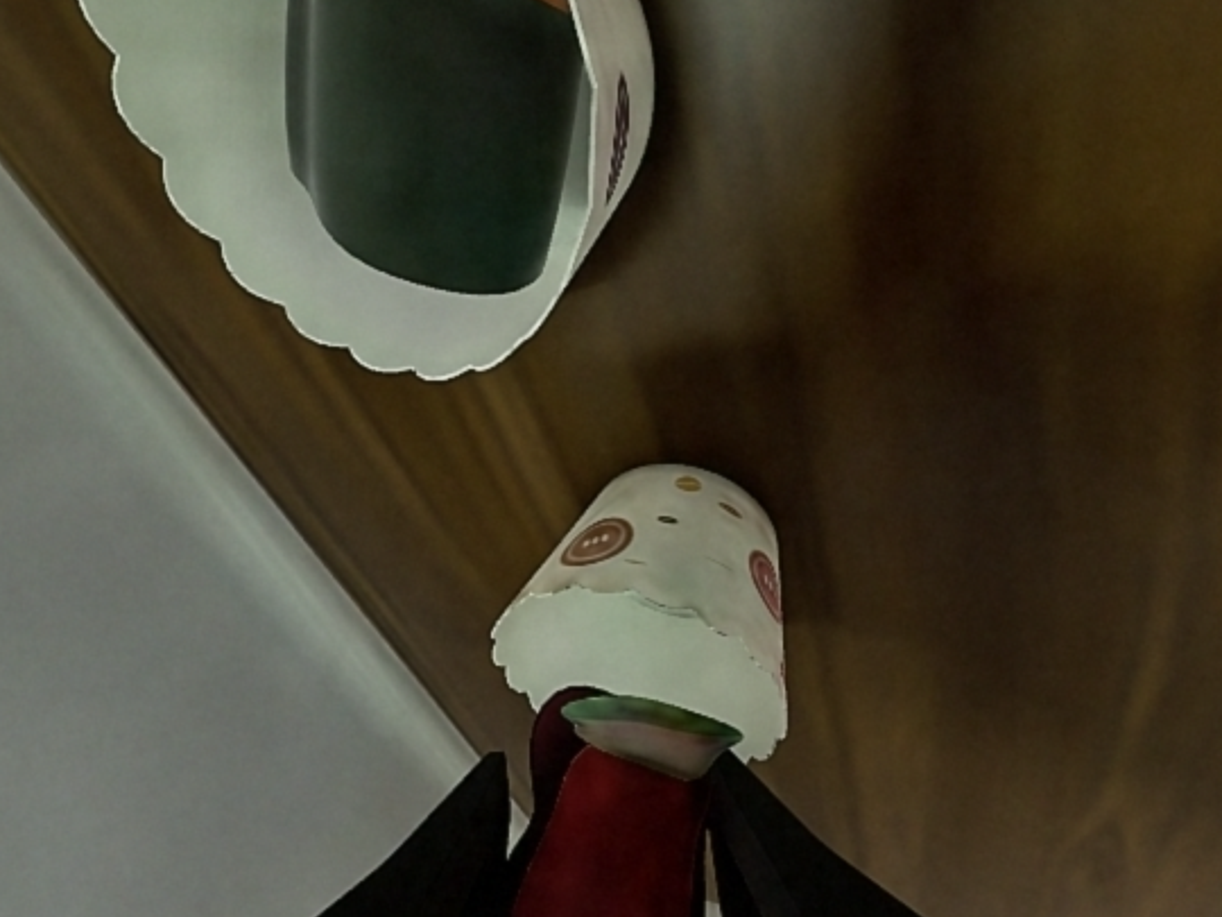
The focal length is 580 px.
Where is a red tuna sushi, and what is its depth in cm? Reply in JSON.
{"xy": [571, 879], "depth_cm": 8.7}
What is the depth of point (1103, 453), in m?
0.106
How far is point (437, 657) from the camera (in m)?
0.230
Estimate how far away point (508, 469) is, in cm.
15.3
